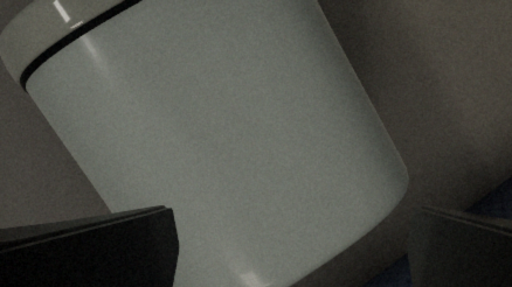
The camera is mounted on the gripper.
Must the jaws be moved left so they line up with the surface at (131, 92)? (Y/N)
Y.

fingertips to the surface at (387, 26) under 24in? (Y/N)
Y.

The surface at (131, 92): how far in front of the fingers, along the direction the hand points? No need to be exact. Answer in a sentence.
The surface at (131, 92) lies ahead of the gripper tips, along the gripper axis, by 4in.

